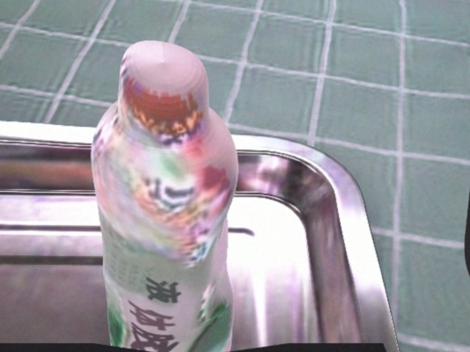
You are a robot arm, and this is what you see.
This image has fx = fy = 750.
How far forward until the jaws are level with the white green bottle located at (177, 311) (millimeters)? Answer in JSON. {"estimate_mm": 61}
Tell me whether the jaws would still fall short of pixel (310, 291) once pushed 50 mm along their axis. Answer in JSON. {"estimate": true}
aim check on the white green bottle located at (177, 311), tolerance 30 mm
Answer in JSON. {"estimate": false}
